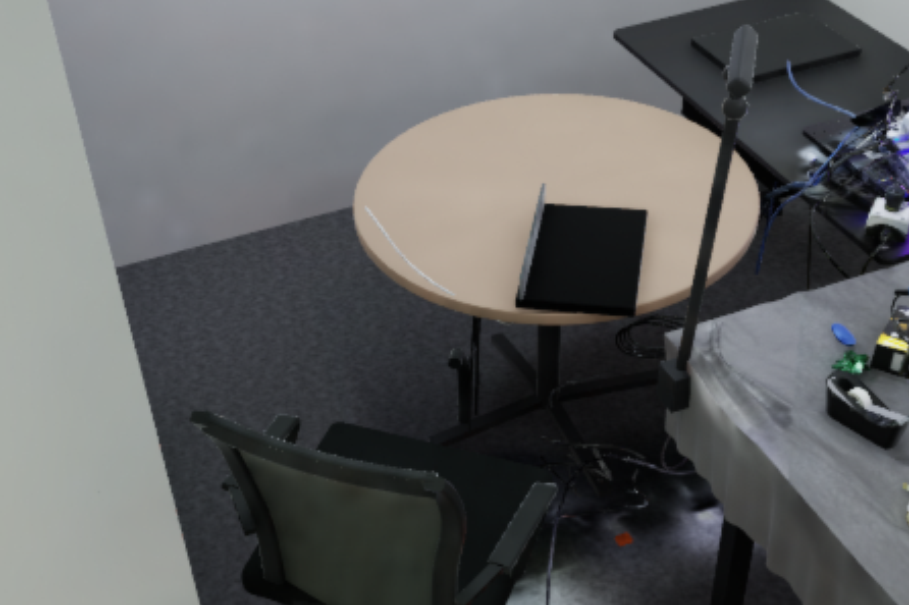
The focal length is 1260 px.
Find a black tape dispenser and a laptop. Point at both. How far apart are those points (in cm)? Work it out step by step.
Black tape dispenser: pixel (887, 430), depth ≈ 212.2 cm
Laptop: pixel (581, 253), depth ≈ 265.7 cm
Gap in the image plane ≈ 53.5 cm
Depth gap = 265.7 - 212.2 = 53.5 cm
Total distance = √(gap in the image plane² + depth gap²) = √(53.5² + 53.5²) = 75.7 cm
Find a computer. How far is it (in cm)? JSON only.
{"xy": [789, 41], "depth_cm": 324.3}
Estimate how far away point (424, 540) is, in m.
2.14
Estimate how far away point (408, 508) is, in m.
2.07
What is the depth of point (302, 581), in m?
2.36
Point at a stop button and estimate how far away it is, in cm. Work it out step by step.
Position in the image: (893, 223)
Opposite edges: (884, 240), (897, 185)
Span in the image = √((897 - 884)² + (240 - 185)²) = 57 px
Real span ≈ 11.2 cm
Depth = focal length × real span / span in the image = 1260 × 11.2 / 57 = 247.6 cm
